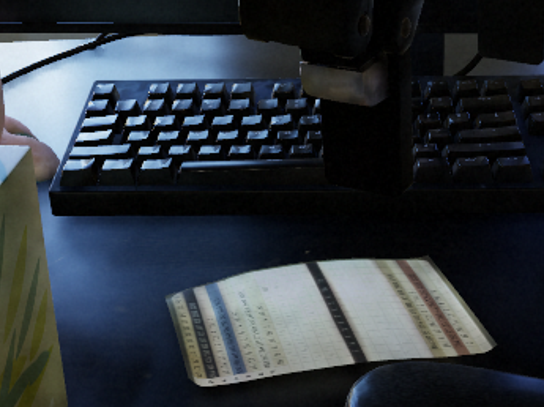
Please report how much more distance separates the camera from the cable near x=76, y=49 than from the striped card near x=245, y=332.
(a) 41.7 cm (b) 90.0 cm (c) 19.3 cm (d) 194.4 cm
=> a
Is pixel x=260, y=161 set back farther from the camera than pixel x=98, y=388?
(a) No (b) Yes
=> b
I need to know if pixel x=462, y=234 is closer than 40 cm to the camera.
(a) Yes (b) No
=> b
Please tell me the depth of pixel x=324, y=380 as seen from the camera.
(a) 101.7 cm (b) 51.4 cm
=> b
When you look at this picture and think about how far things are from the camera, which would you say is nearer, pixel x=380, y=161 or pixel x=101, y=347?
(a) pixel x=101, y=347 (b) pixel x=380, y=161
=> b
